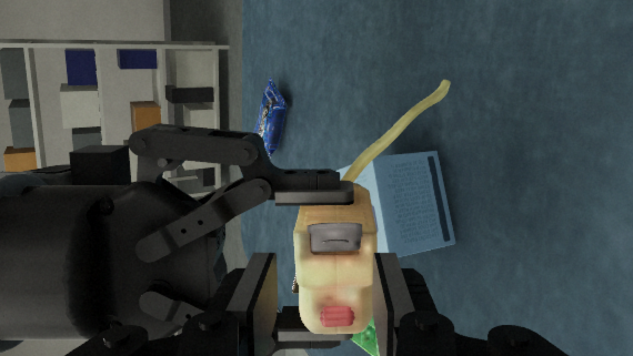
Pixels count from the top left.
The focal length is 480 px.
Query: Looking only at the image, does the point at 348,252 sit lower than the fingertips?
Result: No.
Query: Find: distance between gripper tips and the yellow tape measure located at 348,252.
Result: Close to 50 mm.
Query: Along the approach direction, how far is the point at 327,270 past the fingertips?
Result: Looks like 47 mm.
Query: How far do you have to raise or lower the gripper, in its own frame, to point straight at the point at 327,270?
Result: It's 16 mm down.
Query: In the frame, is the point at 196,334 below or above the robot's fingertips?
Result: In the frame, the point at 196,334 is below the robot's fingertips.
